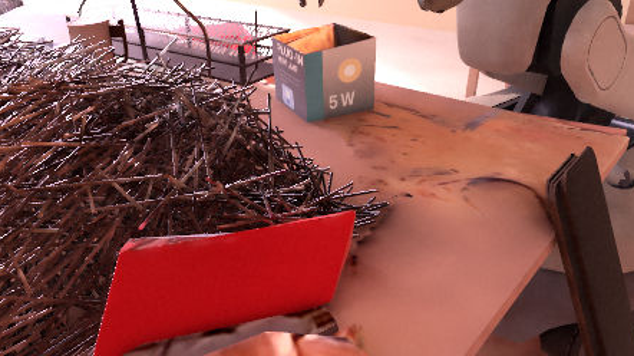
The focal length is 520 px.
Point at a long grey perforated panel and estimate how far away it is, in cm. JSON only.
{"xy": [141, 43], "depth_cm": 111.2}
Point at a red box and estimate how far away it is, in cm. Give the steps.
Position in the image: (184, 277)
Opposite edges: (107, 299), (342, 269)
Size in the image = sqrt((342 - 107)^2 + (299 - 269)^2) = 237 px
True size: about 19.1 cm
Distance = focal length * true size / size in the image = 520 * 19.1 / 237 = 41.9 cm
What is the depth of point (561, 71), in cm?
84.7
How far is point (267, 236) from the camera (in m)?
0.439
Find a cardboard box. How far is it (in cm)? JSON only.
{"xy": [342, 66], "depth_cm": 79.4}
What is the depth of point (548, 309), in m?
0.909
